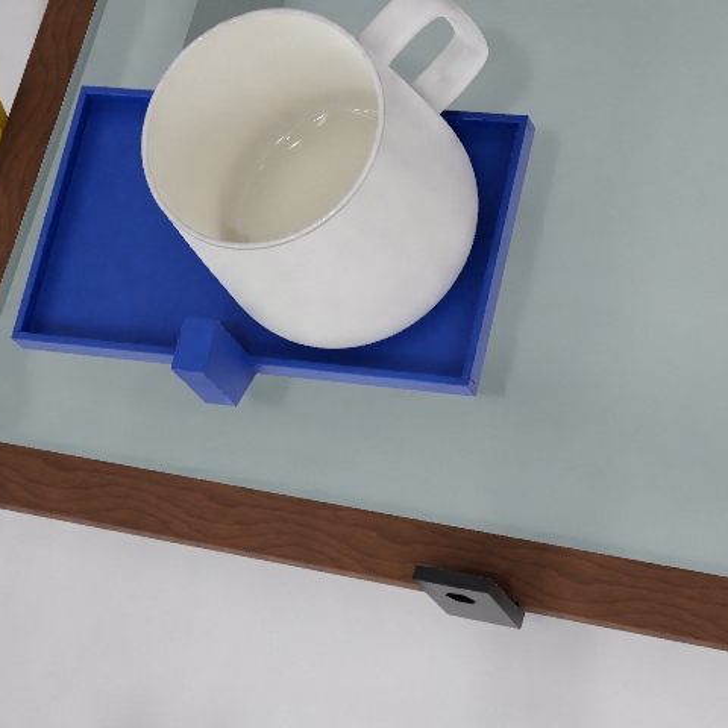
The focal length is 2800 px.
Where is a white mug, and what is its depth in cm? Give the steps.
Location: (258, 112)
Opposite edges: (314, 12), (314, 347)
Size in the image = 347 − 12 = 335 px
Real size ≈ 11.5 cm
Distance from the camera = focal length × real size / size in the image = 2800 × 11.5 / 335 = 96.1 cm
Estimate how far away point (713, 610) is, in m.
0.884
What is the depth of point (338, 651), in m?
0.984
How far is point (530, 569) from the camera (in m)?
0.908
